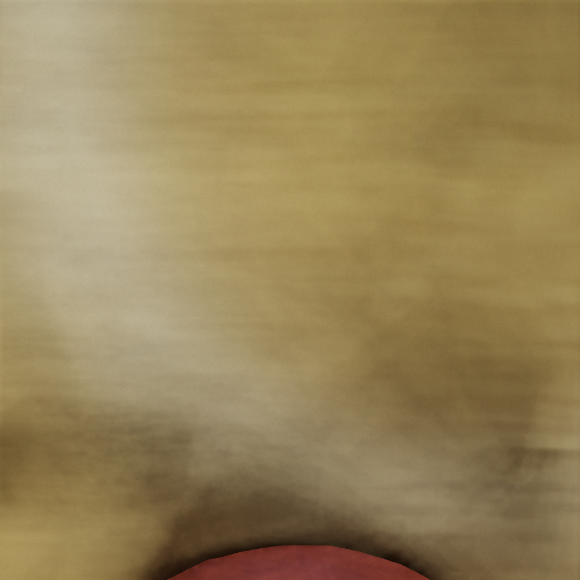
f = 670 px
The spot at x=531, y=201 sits 90mm from the camera.
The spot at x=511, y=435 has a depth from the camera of 100mm.
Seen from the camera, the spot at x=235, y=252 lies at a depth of 91mm.
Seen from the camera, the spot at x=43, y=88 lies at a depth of 85mm.
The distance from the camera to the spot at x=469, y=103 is 87mm.
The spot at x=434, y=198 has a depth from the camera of 90mm.
